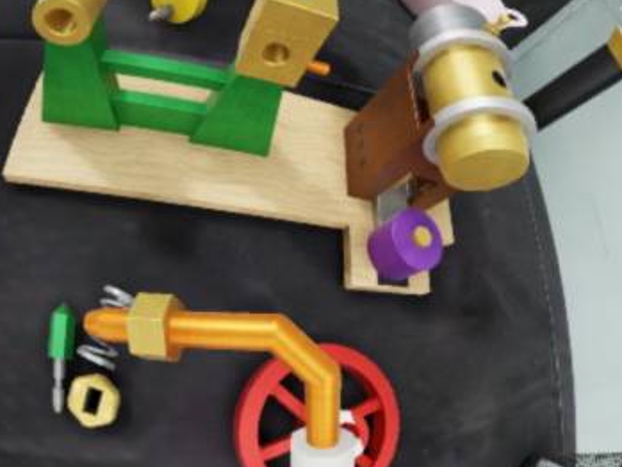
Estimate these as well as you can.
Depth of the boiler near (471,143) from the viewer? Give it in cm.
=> 17.1
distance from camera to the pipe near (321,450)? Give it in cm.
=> 7.8
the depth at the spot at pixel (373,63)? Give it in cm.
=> 34.0
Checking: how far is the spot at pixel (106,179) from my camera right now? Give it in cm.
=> 19.6
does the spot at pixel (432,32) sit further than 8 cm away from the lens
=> yes
